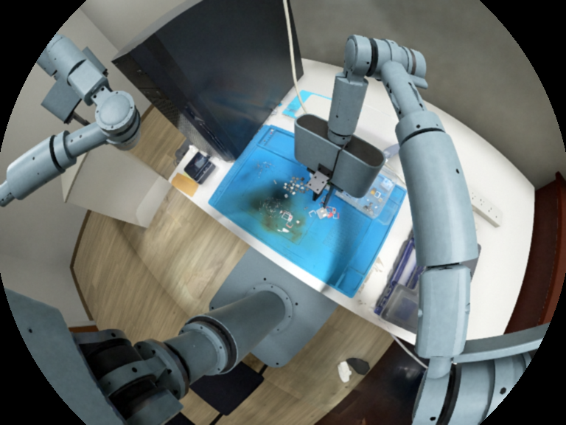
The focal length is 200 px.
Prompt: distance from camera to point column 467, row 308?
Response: 7.9 centimetres

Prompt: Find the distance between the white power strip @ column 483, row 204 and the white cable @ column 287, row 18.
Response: 66.8 centimetres

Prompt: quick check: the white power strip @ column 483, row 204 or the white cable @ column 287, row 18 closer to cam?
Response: the white cable

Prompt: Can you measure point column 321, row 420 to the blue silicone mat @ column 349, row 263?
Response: 140.3 centimetres

